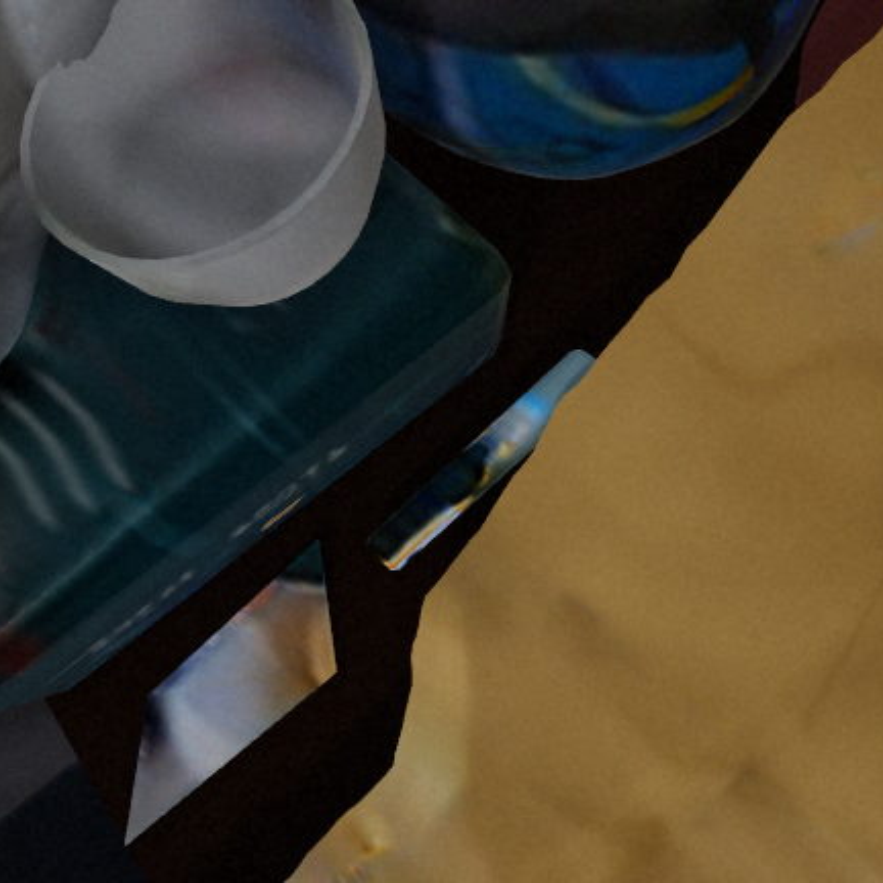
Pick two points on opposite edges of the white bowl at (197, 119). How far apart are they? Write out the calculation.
True size: about 10.0 cm
Opposite edges: (20, 153), (383, 153)
Apparent size = 383 - 20 = 363 px
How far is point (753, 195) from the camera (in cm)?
24.2
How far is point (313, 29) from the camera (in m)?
0.208
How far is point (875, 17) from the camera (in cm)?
26.0
